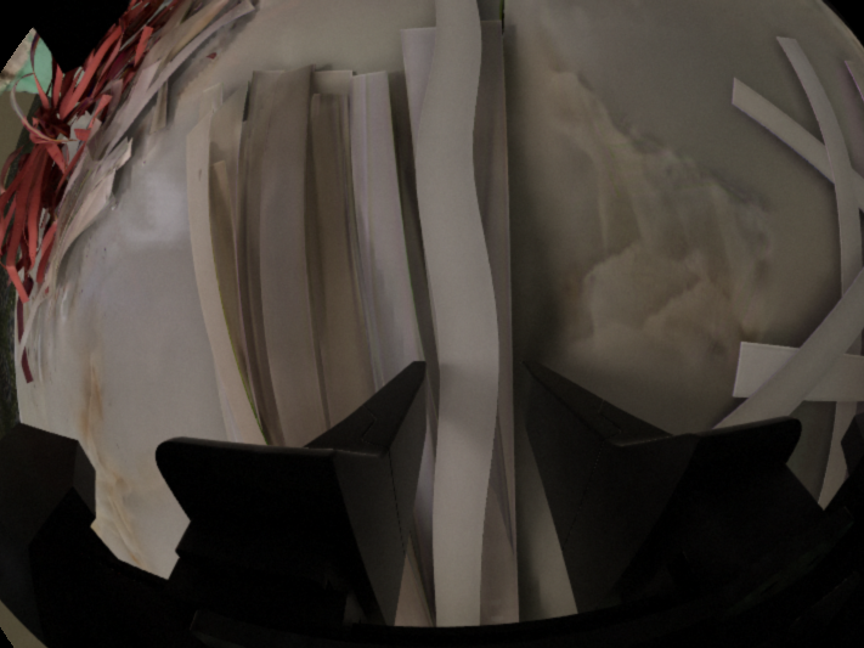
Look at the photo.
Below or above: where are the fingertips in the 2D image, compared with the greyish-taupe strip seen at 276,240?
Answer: In the 2D image, the fingertips are below the greyish-taupe strip seen at 276,240.
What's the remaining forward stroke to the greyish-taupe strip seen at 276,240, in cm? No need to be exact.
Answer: 2 cm along the approach axis.
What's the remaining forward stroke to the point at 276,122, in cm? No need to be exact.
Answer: 5 cm along the approach axis.
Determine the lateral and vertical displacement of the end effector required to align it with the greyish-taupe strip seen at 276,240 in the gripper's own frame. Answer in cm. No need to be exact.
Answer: Go 7 cm left and 4 cm up.
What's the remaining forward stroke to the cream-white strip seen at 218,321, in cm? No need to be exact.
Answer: 1 cm along the approach axis.
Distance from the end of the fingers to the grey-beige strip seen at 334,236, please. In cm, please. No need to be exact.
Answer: roughly 7 cm
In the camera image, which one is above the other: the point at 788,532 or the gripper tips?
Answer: The gripper tips appear above the point at 788,532 in the camera image.
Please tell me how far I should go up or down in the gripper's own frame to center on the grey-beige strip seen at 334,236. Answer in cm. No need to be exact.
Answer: You'd move 4 cm up.
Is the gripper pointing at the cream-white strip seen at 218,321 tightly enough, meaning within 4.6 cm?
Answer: Nope
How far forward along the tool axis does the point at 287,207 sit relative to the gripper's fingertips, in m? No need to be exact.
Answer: 0.03 m.
